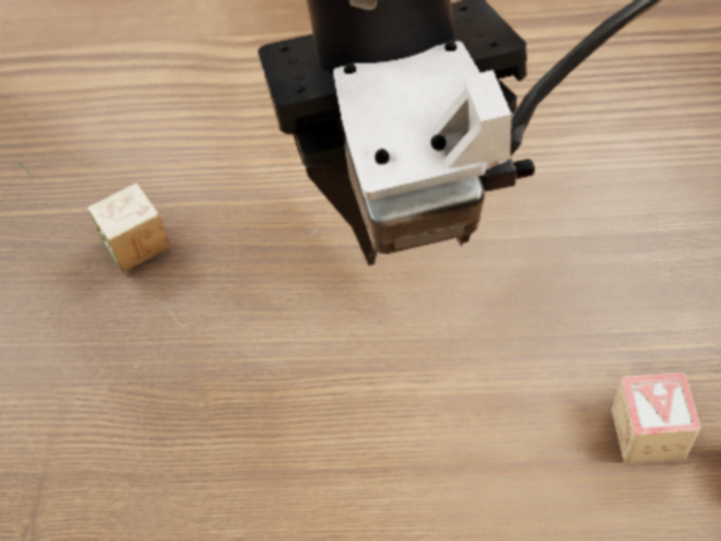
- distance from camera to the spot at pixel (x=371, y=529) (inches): 17.1
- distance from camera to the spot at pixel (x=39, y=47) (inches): 25.7
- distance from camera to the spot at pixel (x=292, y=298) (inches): 20.2
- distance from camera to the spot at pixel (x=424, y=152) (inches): 12.9
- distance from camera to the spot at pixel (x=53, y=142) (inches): 23.5
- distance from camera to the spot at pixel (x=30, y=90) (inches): 24.7
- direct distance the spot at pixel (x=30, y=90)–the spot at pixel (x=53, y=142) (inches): 2.1
